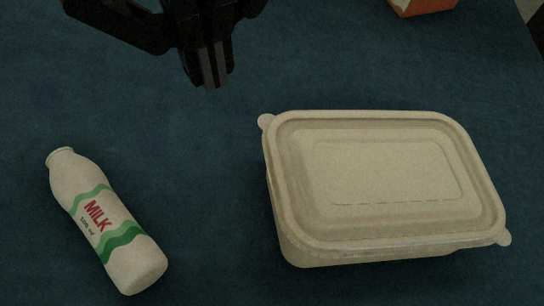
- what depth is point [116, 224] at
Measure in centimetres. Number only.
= 34.1
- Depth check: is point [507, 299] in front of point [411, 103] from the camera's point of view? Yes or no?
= yes
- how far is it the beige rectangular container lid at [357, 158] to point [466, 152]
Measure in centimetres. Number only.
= 10.5
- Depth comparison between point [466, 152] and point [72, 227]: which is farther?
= point [466, 152]
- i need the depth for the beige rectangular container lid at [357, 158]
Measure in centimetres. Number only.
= 39.0
